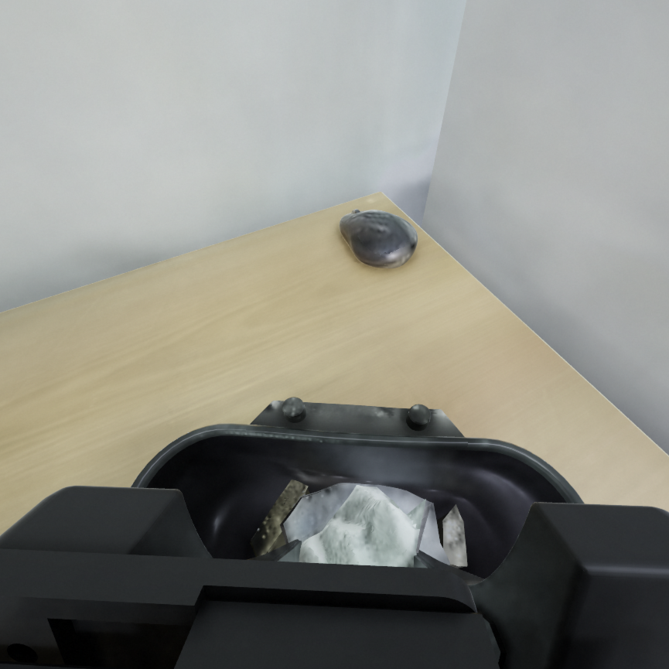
What distance is the dark computer mouse @ column 394, row 246 from the camera at?

43.1 cm.

What is the Euclidean distance between the dark computer mouse @ column 394, row 246 and the surface at column 189, row 271?

28.4 cm.

Could you estimate how far the surface at column 342, row 528 is from the camera?

13.4 cm.

how far the surface at column 208, row 118 from the surface at column 392, row 476

51.5 cm.

